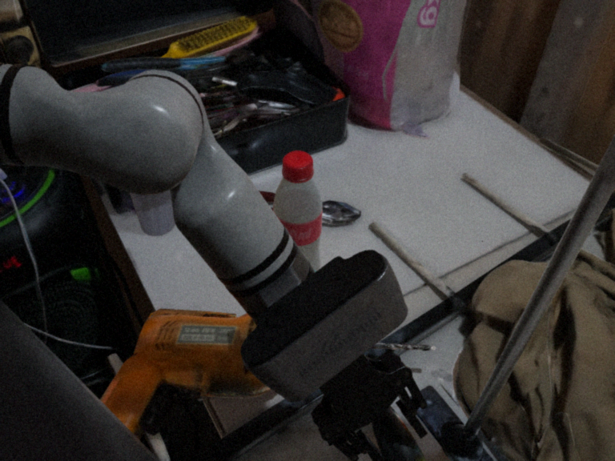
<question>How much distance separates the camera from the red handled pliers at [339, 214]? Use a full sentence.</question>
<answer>From the lens, the red handled pliers at [339, 214] is about 71.4 cm away.</answer>
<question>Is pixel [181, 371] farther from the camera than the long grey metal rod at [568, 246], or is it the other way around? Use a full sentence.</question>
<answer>Given pixel [181, 371] and the long grey metal rod at [568, 246], the farther one from the lens is pixel [181, 371].</answer>
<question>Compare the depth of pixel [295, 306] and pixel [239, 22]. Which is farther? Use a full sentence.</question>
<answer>Of pixel [295, 306] and pixel [239, 22], the one sitting further away is pixel [239, 22].</answer>
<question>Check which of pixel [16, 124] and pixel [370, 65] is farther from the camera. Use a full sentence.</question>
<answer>Of pixel [16, 124] and pixel [370, 65], the camera is farther from pixel [370, 65].</answer>
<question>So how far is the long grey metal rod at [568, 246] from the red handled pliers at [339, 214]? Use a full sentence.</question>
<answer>From the long grey metal rod at [568, 246] to the red handled pliers at [339, 214] it is 40.9 cm.</answer>
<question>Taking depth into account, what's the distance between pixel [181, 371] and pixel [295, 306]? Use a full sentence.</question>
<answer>The distance of pixel [181, 371] from pixel [295, 306] is about 23.2 cm.</answer>
